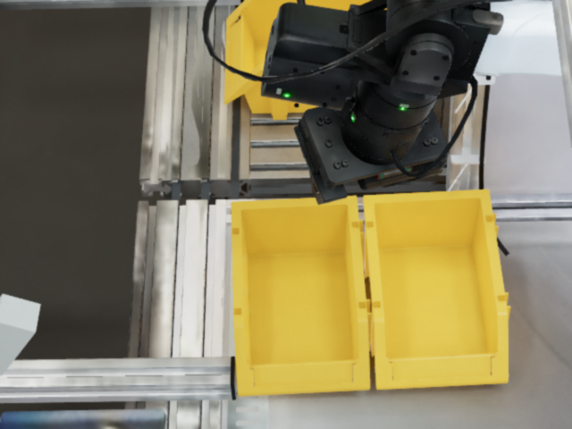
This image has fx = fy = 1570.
Please tell me the depth of the yellow bin at <307, 318> as seen from the camera. Roughly is fine. Reply in plain English.
The yellow bin at <307, 318> sits 1.5 m from the camera.
Range to the spot at pixel <4, 90>? Roughly is fine. Reply in plain English.
The scene depth at the spot at pixel <4, 90> is 2.7 m.
am i right that the spot at pixel <368, 120> is further from camera than the spot at pixel <287, 407>
Return a boolean.
False
Which is farther out, the spot at pixel <268, 88> or the spot at pixel <495, 320>? Reply in plain English.
Comparing the spot at pixel <495, 320> and the spot at pixel <268, 88>, the more distant object is the spot at pixel <495, 320>.
From the viewpoint of this shot, is the spot at pixel <61, 71> under 2 m away? Return a boolean.
False
What distance separates the spot at pixel <445, 414> from the camera? Roughly is fine. Reply in plain English.
Looking through the camera, the spot at pixel <445, 414> is about 1.4 m away.
